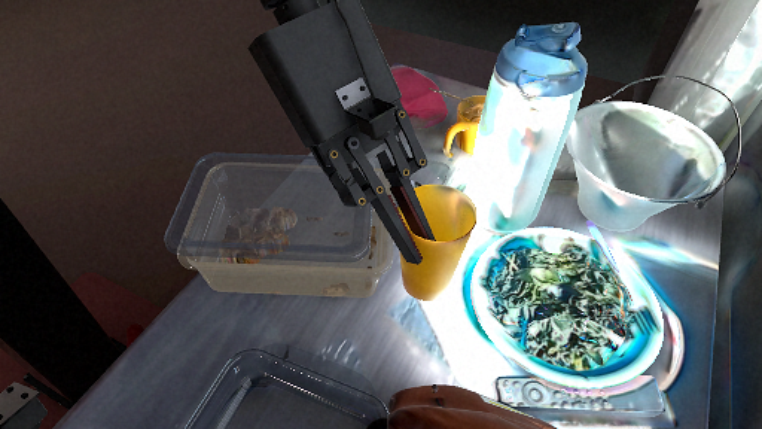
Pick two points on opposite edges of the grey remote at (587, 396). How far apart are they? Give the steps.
Physical size ~ 18.3 cm
Edges: (498, 396), (660, 396)
Apparent size = 660 - 498 = 162 px
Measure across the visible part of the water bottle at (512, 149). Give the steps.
Physical size ~ 10.7 cm
Edges: (476, 139), (556, 162)
Apparent size = sqrt((556 - 476)**2 + (162 - 139)**2) = 83 px
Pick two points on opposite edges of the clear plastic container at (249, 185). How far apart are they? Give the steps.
Physical size ~ 24.7 cm
Edges: (178, 202), (371, 211)
Apparent size = sqrt((371 - 178)**2 + (211 - 202)**2) = 193 px
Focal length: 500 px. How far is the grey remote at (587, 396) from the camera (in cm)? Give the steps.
Depth = focal length * physical size / apparent size = 500 * 18.3 / 162 = 56.5 cm
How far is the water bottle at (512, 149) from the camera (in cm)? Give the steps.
Depth = focal length * physical size / apparent size = 500 * 10.7 / 83 = 64.5 cm
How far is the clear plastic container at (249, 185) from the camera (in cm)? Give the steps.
Depth = focal length * physical size / apparent size = 500 * 24.7 / 193 = 64.0 cm
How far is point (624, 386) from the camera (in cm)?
56.9
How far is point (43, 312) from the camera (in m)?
1.067
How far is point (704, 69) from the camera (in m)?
0.858
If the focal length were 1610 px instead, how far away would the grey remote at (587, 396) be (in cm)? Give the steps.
Depth = focal length * physical size / apparent size = 1610 * 18.3 / 162 = 181.9 cm
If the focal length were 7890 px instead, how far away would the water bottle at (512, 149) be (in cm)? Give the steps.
Depth = focal length * physical size / apparent size = 7890 * 10.7 / 83 = 1017.1 cm
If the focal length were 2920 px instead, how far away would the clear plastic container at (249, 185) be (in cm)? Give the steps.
Depth = focal length * physical size / apparent size = 2920 * 24.7 / 193 = 373.7 cm
